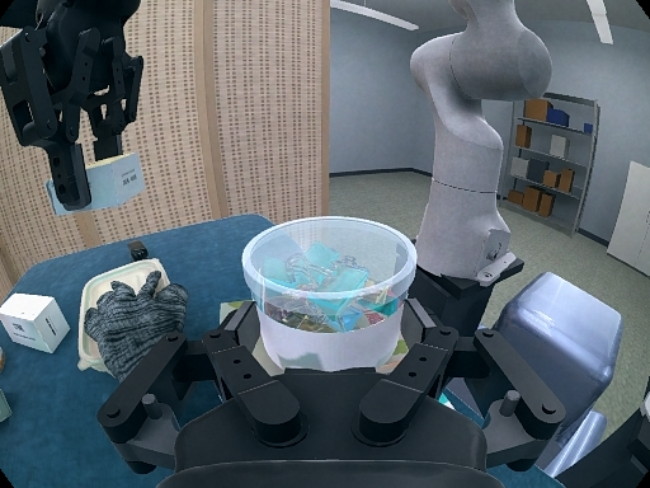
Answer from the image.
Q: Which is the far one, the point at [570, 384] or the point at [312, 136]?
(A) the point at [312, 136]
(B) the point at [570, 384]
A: A
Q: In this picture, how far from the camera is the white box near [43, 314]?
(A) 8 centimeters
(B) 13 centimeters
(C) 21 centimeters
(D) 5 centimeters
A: C
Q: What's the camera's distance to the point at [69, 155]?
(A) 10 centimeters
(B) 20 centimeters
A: A
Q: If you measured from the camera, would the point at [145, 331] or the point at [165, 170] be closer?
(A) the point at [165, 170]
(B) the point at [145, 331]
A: B
